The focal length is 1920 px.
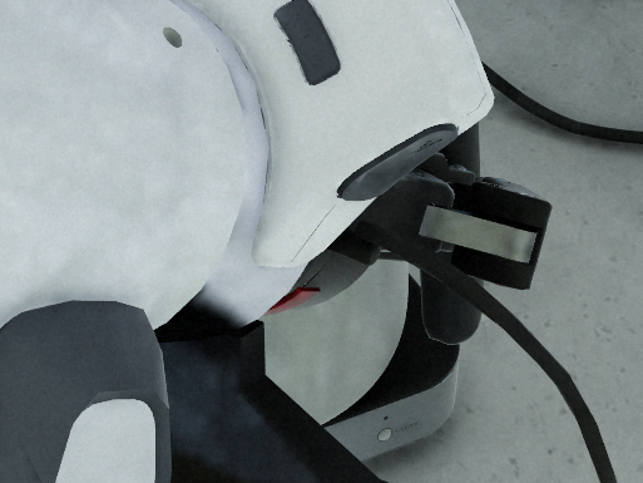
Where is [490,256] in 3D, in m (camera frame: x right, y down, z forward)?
(0.049, 0.004, 0.555)

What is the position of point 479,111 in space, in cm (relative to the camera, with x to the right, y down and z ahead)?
(3.7, -3.1, 45.3)

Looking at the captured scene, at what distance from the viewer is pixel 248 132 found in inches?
17.41

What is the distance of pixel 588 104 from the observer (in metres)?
0.968

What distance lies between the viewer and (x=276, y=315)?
2.204 feet

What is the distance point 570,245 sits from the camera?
88.1cm

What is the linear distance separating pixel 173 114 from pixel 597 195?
0.517 meters

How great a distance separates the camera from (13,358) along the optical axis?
37.3 cm

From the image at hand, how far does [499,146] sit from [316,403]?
275 mm

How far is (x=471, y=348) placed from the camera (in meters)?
0.826

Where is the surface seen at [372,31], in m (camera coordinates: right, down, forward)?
(0.012, -0.049, 0.449)

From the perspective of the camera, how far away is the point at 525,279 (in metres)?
0.554

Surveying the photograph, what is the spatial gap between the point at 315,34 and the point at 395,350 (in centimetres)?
32.8

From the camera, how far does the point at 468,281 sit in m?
0.479

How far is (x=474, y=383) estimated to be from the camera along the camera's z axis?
2.655 ft

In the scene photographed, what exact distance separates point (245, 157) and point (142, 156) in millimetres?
44
